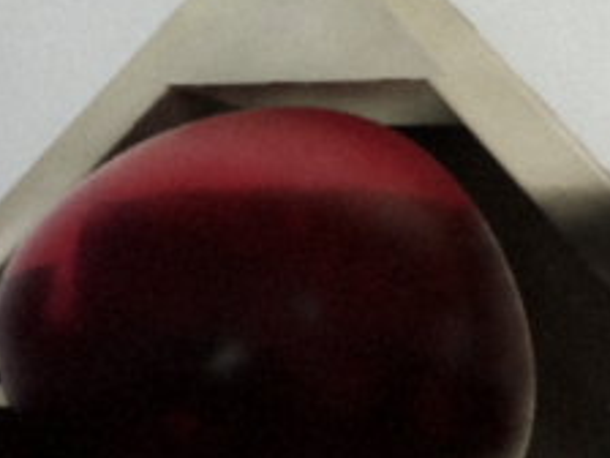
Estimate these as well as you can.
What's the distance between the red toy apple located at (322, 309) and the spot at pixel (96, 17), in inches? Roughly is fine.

5 in

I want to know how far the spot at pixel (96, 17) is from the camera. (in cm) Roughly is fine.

20 cm

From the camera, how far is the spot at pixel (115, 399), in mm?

92 mm

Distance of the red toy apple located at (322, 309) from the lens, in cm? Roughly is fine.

9 cm

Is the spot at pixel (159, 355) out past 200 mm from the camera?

no

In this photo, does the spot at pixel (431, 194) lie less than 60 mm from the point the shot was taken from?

no

